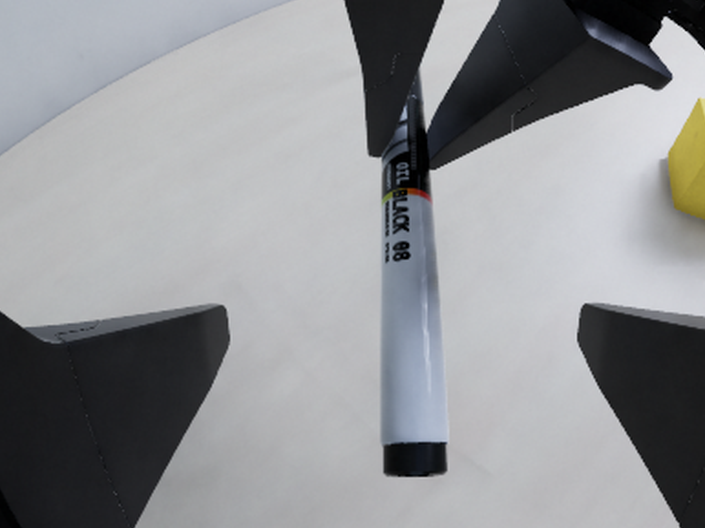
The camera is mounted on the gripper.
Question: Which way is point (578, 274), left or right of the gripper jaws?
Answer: right

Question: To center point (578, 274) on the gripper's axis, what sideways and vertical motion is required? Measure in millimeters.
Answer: right: 99, then down: 19

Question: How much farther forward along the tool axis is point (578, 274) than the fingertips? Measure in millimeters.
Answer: 119

